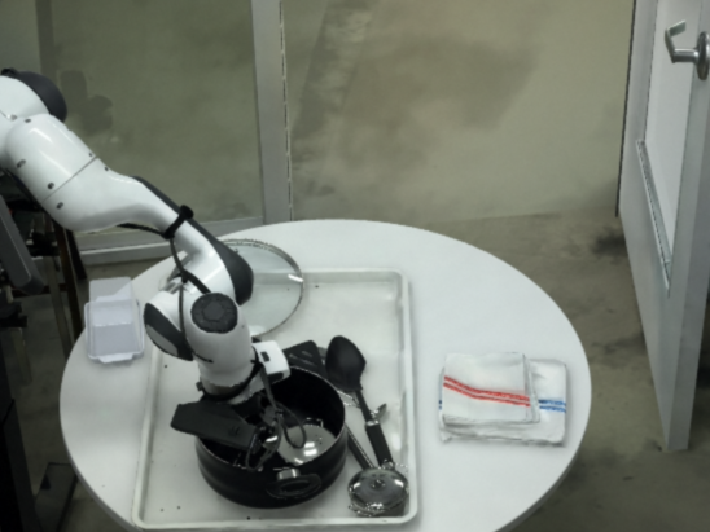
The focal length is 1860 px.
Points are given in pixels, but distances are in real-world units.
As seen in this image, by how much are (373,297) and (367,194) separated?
148.6 cm

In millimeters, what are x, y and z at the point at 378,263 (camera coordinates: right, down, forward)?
(44, -5, 3447)

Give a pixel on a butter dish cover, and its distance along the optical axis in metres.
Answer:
[117, 319], 3.214 metres

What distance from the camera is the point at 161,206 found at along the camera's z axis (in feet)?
9.187

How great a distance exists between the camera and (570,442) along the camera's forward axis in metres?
3.064

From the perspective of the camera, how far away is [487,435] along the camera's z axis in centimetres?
306.1

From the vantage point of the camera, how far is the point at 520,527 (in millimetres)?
3882

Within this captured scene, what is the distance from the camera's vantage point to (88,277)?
457.9 centimetres

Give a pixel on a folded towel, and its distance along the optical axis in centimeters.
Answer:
(485, 398), 310.0 centimeters

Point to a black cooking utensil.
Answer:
(343,372)

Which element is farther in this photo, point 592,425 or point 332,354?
point 592,425

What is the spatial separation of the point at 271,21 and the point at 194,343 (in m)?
1.685

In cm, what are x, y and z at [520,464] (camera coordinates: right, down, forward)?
(26.9, 32.2, 302.6)

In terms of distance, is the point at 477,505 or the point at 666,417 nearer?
the point at 477,505

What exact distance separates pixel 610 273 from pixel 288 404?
1.636 metres

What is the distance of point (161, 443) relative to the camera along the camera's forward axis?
3074mm

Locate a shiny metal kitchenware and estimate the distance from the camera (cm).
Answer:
(363,513), 289.0 cm

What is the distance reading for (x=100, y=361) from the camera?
3.237 m

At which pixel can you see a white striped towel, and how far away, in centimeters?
[551, 431], 305.4 centimeters

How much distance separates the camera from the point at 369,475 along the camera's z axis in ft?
9.662

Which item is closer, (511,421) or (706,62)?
(511,421)

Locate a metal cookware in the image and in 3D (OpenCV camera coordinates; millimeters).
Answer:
[386, 480], at (50, 339, 2934)

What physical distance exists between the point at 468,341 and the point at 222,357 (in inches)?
26.30
